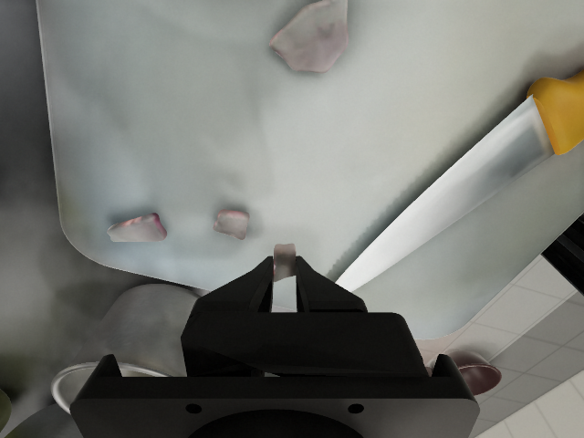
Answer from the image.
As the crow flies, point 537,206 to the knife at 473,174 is 6.4 cm.
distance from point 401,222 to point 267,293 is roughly 10.0 cm
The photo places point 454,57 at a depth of 15.4 cm.
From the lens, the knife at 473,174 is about 17.9 cm away.
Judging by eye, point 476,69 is 15.7 cm from the camera.
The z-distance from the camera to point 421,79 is 16.0 cm.
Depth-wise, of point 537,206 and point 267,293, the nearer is point 267,293.
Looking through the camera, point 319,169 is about 18.9 cm away.
